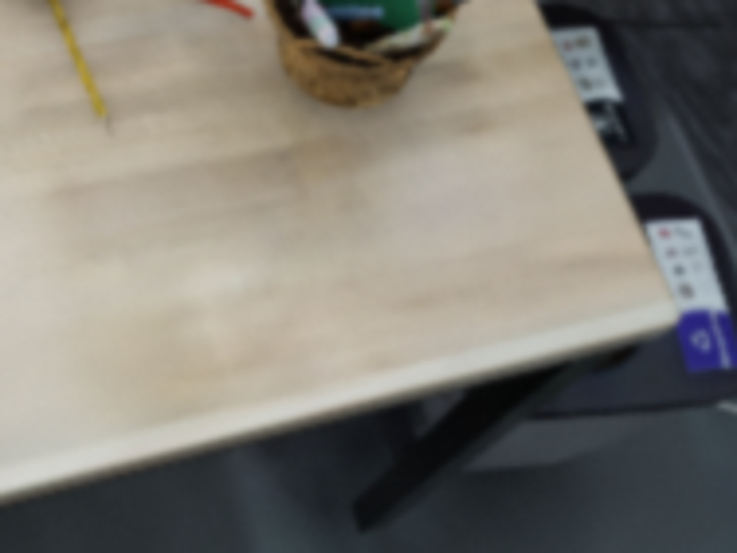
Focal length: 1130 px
Now determine: the dark bin lid near <652, 386> or the brown wicker basket near <331, 88>, which is farther from the camera?
The dark bin lid.
how far away is the point at <288, 166> from the camera in this shot
Approx. 95 cm.
Which is nearer to the camera, would you say: the point at <542, 41> or the point at <672, 386>?
The point at <542, 41>.
How far is the point at <107, 198> from where the picture was taken?
Approx. 90 cm.
Along the viewing direction, how far away is the point at <503, 343>?
Approx. 93 cm.
Range to the point at <190, 425>?
Approx. 85 cm.
